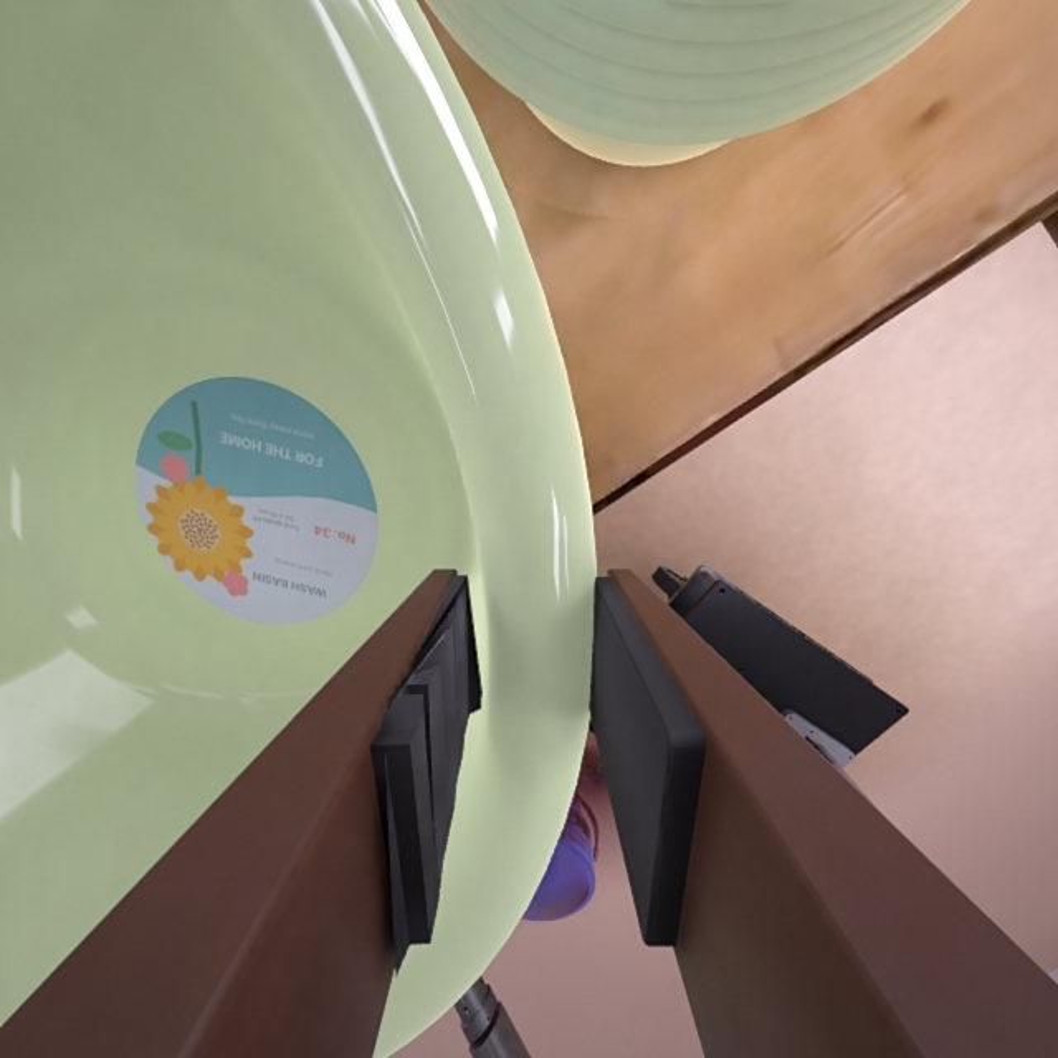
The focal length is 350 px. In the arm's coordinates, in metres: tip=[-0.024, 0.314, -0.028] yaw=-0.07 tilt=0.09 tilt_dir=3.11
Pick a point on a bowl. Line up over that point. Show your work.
Bowl: at (577, 124)
Where the gripper would land: (542, 560)
Gap right in the image ≈ 0.010 m
Gap up in the image ≈ 0.194 m
Image right, in the arm's axes = (cos(yaw), sin(yaw)) = (cos(-0.07), sin(-0.07)) = (0.998, -0.070)
Image up, in the arm's axes = (-sin(yaw), cos(yaw)) = (0.070, 0.998)
Move = gap right × image right + gap up × image up = 0.010 × (0.998, -0.070) + 0.194 × (0.070, 0.998) = (0.024, 0.193) m
New position = tip + move = (-0.024, 0.314) + (0.024, 0.193) = (0.000, 0.507) m
Length of the move = √(0.024² + 0.193²) = 0.194 m
Lined up to begin with (within 0.02 m)? 0.194 ≥ 0.02, so no
